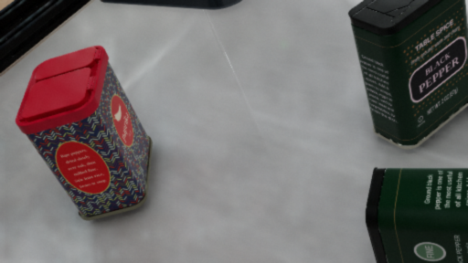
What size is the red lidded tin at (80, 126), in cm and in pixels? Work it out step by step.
Actual span ≈ 10.3 cm
Edges: (46, 60), (125, 211)
Span in the image = sqrt((125 - 46)^2 + (211 - 60)^2) = 170 px
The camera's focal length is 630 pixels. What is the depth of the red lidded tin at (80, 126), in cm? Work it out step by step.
Distance = focal length * actual span / span in the image = 630 * 10.3 / 170 = 38.2 cm
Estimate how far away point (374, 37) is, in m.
0.311
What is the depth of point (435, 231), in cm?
24.2
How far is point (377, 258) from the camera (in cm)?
26.6
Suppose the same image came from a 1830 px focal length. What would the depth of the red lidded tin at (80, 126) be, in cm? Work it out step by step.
Distance = focal length * actual span / span in the image = 1830 * 10.3 / 170 = 110.9 cm
